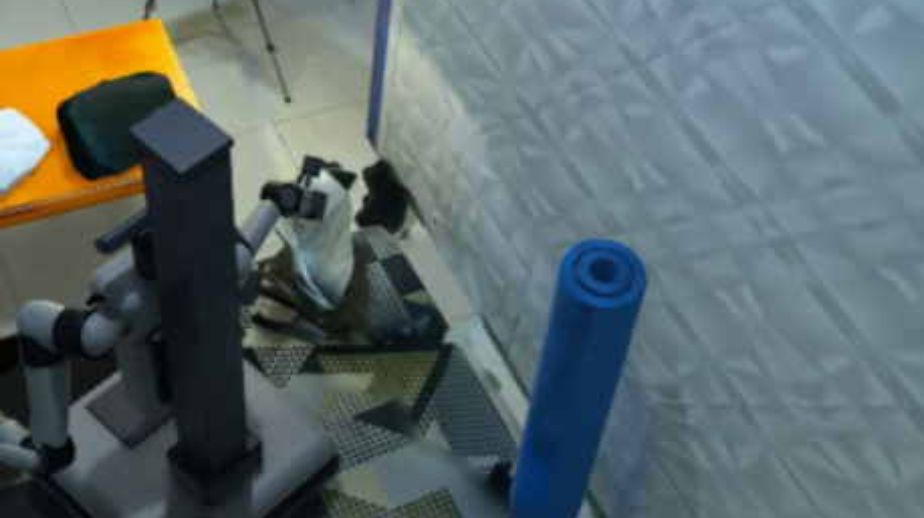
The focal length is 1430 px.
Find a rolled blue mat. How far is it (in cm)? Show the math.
Pixel: (573, 440)
Edge pixels: (534, 376), (613, 399)
Apparent size = √((613 - 534)² + (399 - 376)²) = 82 px
True size ≈ 16.2 cm
Depth = focal length × true size / apparent size = 1430 × 16.2 / 82 = 282.5 cm
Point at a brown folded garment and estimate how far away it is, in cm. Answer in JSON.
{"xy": [277, 281], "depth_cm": 346.2}
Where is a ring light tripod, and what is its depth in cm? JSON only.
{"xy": [269, 45], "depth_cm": 392.2}
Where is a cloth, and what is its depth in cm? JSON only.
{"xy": [271, 315], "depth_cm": 345.9}
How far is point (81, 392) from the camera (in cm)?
329.4
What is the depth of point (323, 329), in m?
3.465
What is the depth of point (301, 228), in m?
3.345
